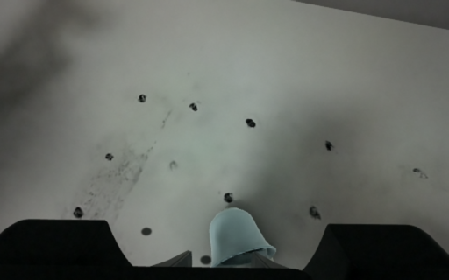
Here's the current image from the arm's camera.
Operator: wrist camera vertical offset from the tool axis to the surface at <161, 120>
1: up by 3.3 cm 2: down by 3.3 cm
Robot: 1: up by 3.3 cm
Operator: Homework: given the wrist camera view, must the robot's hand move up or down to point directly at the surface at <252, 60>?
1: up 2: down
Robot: 1: up
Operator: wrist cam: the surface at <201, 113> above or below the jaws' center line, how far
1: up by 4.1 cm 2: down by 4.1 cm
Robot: 1: up by 4.1 cm
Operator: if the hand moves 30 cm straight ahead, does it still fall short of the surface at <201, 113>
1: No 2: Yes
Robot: 1: No
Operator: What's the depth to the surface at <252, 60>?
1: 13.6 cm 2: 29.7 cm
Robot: 2: 29.7 cm
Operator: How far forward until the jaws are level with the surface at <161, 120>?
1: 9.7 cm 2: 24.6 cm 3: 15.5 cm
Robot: 3: 15.5 cm
